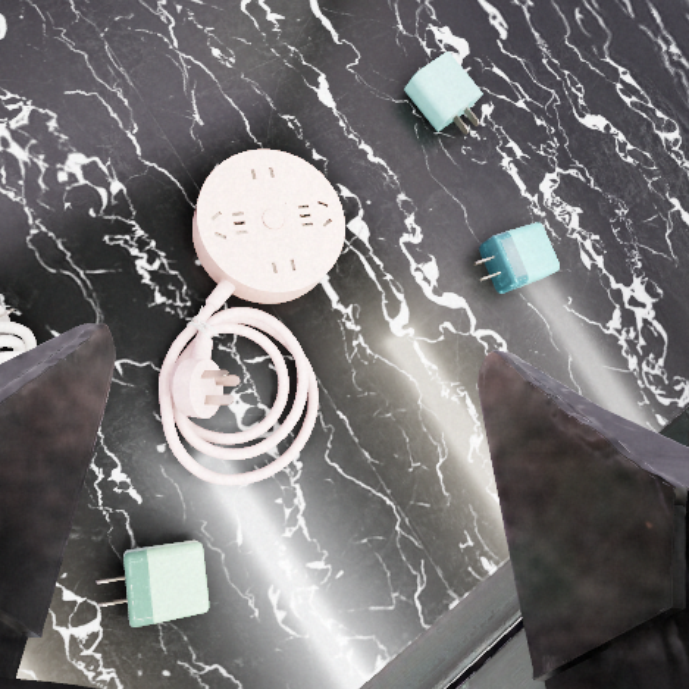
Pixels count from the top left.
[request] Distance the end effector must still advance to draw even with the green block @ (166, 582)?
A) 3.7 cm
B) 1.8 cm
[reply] B)
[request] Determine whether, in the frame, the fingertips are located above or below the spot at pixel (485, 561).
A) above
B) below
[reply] A)
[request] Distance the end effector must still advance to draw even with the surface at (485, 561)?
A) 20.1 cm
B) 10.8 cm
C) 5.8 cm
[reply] C)
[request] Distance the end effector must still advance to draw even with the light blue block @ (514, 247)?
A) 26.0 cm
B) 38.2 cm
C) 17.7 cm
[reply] A)
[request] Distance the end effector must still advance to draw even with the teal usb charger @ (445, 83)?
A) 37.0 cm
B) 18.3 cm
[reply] A)
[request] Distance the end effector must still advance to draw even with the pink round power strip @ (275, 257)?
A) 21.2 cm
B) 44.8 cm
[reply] A)
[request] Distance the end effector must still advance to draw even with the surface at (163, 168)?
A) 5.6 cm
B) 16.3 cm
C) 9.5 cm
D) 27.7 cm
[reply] D)
